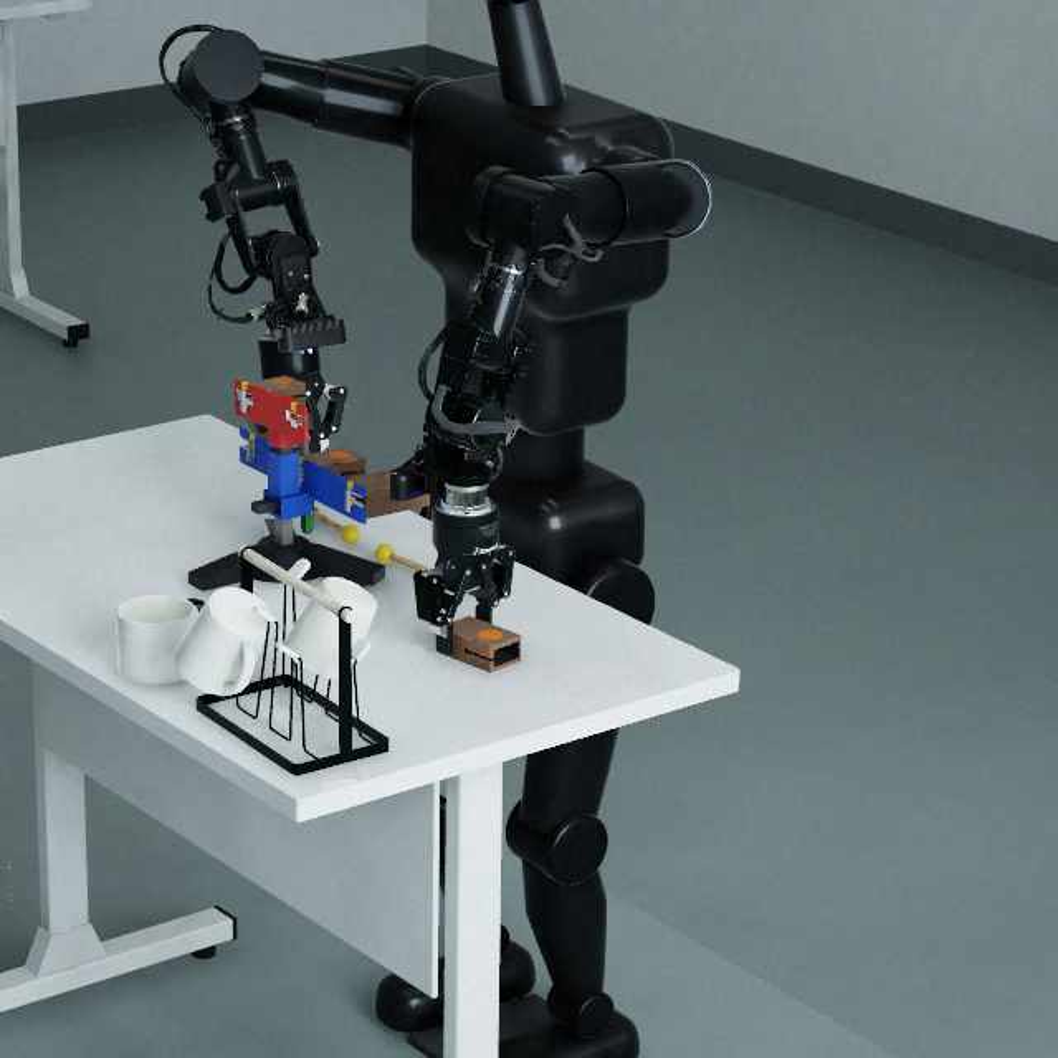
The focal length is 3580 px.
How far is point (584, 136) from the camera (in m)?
4.170
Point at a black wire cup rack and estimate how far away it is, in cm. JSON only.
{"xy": [344, 752], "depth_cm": 376.1}
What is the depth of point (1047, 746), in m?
5.714
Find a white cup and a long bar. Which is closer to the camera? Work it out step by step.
White cup: at (223, 632), depth ≈ 378.5 cm
Long bar: at (303, 496), depth ≈ 426.3 cm
Compare the depths: 378.5 < 426.3
Closer: white cup
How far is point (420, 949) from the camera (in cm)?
404.4
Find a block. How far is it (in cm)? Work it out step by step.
Location: (475, 647)
Opposite edges: (453, 634), (520, 659)
Apparent size = √((520 - 453)² + (659 - 634)²) = 72 px
Actual size ≈ 8.1 cm
Depth = focal length × actual size / apparent size = 3580 × 8.1 / 72 = 402.8 cm
